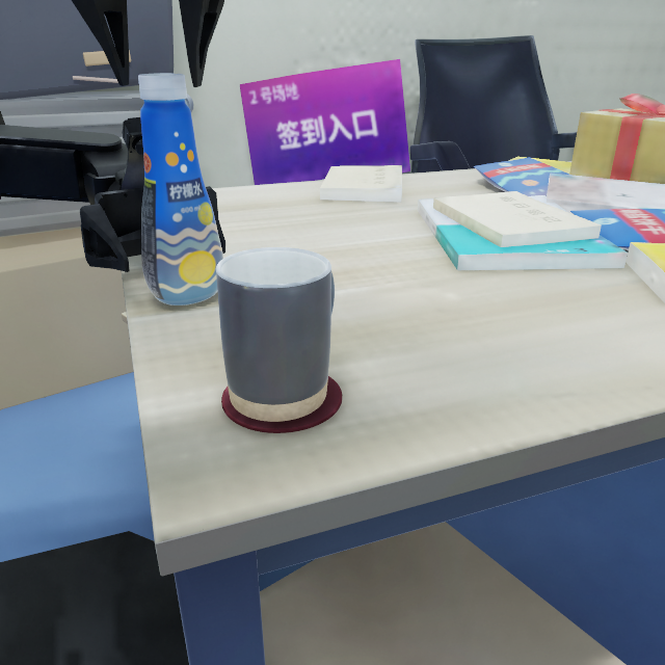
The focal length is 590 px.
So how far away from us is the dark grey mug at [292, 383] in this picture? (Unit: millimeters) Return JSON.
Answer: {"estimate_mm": 404}
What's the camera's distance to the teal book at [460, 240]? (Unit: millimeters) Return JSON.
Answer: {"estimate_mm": 738}
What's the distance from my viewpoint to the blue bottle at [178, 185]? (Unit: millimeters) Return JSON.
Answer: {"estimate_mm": 547}
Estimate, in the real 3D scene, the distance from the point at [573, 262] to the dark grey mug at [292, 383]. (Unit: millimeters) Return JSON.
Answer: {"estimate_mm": 444}
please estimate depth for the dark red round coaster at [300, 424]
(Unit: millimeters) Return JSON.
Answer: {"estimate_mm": 415}
